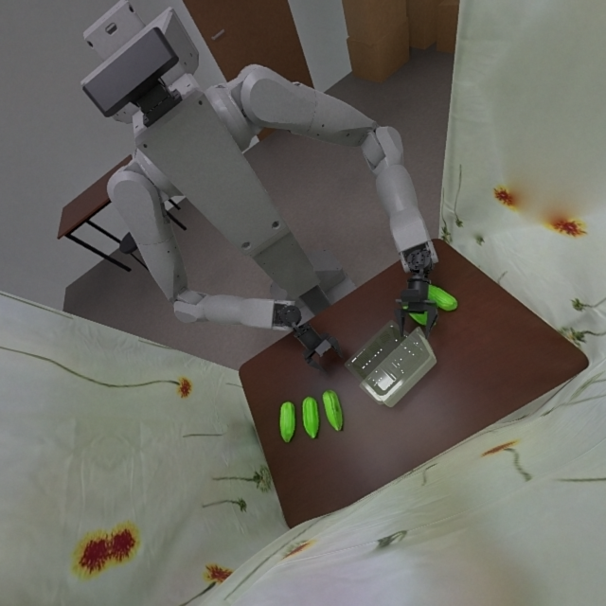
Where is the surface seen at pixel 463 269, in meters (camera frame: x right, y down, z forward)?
(0.575, -0.120, 0.919)

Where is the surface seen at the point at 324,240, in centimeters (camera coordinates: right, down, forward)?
(18.3, -54.1, 220.7)

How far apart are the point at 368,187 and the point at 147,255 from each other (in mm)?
2018

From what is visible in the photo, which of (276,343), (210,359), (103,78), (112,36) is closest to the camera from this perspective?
(103,78)

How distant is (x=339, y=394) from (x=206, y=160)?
805 millimetres

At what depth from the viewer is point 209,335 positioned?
223.8 centimetres

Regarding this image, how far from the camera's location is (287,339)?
1.07 metres

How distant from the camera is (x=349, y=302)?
3.393ft

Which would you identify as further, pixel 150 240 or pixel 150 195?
pixel 150 240

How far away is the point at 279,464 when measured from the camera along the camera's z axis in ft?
2.87

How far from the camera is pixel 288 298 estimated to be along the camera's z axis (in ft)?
5.21

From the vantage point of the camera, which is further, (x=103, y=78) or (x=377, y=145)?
(x=377, y=145)

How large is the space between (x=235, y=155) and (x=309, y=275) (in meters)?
0.64

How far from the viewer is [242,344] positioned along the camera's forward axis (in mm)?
2065

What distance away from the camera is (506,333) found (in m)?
0.79

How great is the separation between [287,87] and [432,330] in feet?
2.72

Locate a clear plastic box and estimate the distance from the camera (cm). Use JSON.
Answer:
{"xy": [389, 373], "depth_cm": 66.2}

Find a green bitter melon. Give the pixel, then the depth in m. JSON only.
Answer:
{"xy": [334, 418], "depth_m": 0.831}

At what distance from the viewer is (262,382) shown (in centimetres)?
103.0
